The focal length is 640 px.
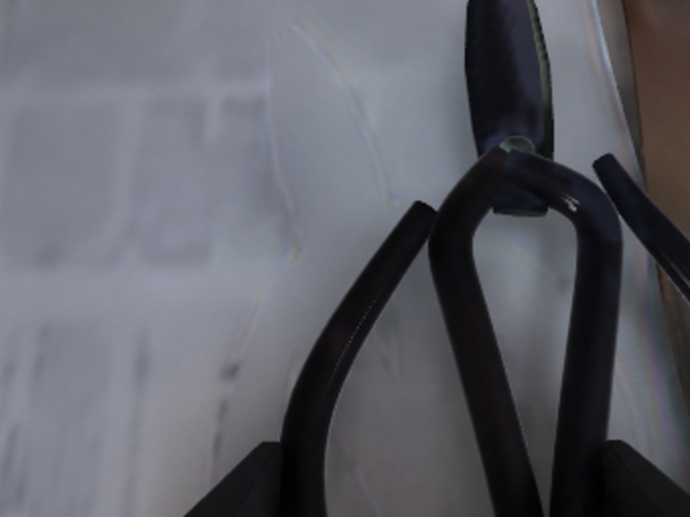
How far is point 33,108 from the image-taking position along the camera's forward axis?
0.195m

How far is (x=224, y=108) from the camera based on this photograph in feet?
0.610

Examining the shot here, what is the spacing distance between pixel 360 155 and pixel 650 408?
9.7 cm

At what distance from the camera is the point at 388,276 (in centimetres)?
11.7

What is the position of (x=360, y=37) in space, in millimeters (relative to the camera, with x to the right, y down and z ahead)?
(5, -65, 189)

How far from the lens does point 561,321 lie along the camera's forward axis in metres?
0.154

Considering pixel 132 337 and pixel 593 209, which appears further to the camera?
pixel 132 337

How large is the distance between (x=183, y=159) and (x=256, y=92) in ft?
0.093

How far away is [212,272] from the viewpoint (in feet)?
0.557

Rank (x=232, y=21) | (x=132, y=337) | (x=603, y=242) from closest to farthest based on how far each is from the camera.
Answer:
1. (x=603, y=242)
2. (x=132, y=337)
3. (x=232, y=21)

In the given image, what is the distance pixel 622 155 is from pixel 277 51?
0.337ft

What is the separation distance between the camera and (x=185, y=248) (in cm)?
17.3

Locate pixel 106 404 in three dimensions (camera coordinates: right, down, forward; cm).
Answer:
(-5.8, 3.6, 16.3)

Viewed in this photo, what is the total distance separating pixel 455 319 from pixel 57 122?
138 mm

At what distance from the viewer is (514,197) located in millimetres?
121

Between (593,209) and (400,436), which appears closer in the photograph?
(593,209)

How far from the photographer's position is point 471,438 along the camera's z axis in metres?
0.148

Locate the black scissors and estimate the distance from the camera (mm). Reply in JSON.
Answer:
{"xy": [510, 80], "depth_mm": 131}
